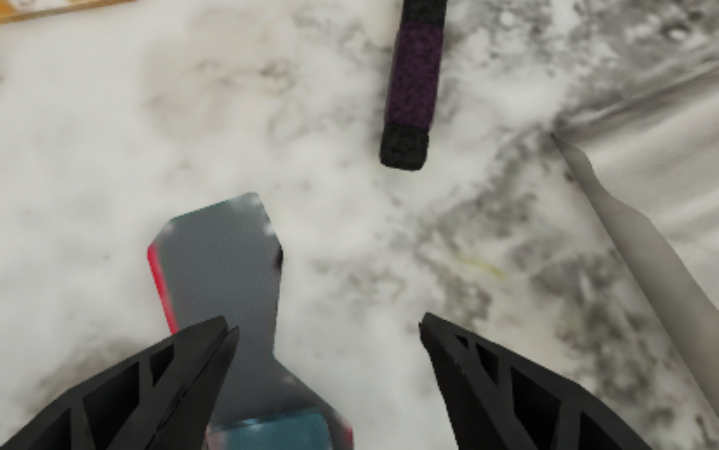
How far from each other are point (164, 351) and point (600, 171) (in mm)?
159

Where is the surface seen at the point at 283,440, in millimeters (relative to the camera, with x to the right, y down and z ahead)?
(-27, 72, 141)

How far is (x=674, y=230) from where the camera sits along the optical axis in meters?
0.145

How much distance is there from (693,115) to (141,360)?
204 mm

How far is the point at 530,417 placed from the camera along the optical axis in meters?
0.084

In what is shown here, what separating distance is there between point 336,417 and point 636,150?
5.93 inches

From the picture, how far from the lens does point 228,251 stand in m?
0.154

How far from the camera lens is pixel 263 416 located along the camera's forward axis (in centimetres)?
14.8

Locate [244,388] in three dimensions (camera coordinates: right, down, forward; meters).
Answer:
(-0.043, 0.058, 0.149)

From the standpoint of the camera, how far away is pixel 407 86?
0.155 meters

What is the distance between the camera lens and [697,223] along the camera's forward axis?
0.477 feet

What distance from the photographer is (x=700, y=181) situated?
0.151 m

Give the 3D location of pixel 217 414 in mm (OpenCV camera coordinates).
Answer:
(-52, 67, 146)

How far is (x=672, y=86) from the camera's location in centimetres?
17.5

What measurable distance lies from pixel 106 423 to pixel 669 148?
199 millimetres

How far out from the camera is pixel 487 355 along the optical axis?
0.094 meters
